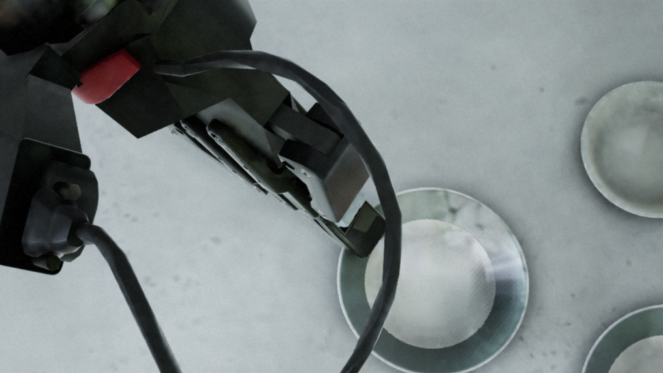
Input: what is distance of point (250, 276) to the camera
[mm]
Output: 461 millimeters.
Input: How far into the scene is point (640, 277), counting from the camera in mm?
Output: Approximately 455 millimeters.
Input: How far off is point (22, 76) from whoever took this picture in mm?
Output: It's roughly 304 millimeters from the lens.
